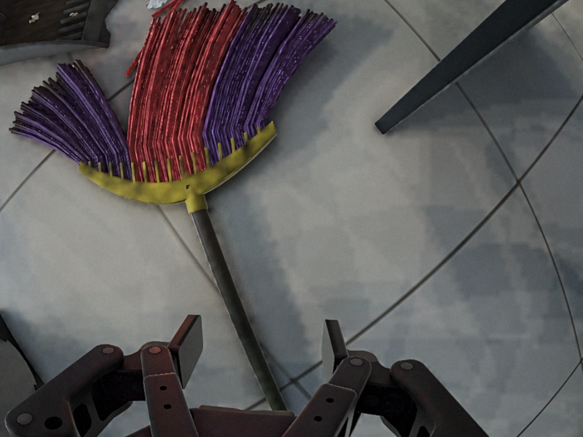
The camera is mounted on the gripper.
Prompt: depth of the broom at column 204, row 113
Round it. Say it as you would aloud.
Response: thirty-one centimetres

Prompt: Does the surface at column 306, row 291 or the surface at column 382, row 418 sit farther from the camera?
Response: the surface at column 306, row 291

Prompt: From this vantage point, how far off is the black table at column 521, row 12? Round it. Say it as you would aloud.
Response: eleven centimetres

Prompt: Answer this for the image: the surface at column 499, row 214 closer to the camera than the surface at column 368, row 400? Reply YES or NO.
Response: NO

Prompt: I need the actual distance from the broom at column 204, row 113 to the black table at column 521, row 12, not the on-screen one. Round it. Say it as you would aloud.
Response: twenty-nine centimetres

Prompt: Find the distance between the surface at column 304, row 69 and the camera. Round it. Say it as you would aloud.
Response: thirty-four centimetres

